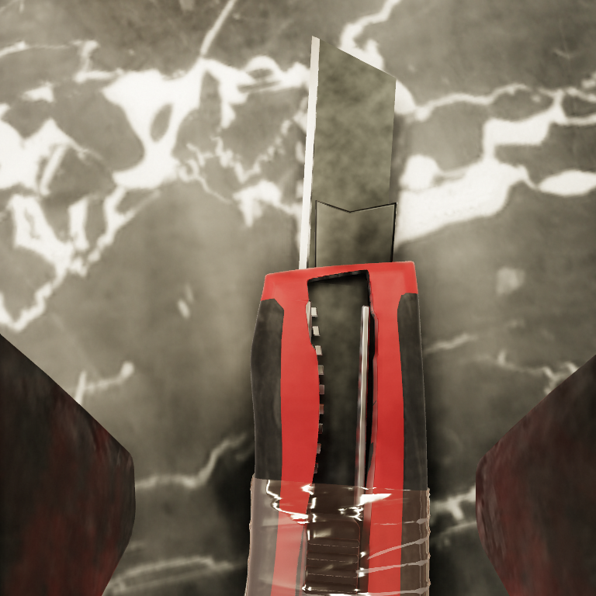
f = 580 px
Query: the camera and the spot at x=398, y=2 less than 8.6 centimetres apart? Return a boolean.
Result: false
Query: What's the z-distance of the spot at x=341, y=232 from the camera (centimetres)? Say it as you would aloud.
Result: eleven centimetres
Query: What's the depth of the spot at x=44, y=334 in this frame (centimetres)? Say it as you would aloud.
Result: thirteen centimetres
Query: Depth to the spot at x=36, y=152, please. Report lengths in centimetres. Say it as you would aloud.
Result: thirteen centimetres
Query: Does the spot at x=282, y=136 lie beyond 20 centimetres of the camera? Return a boolean.
Result: false
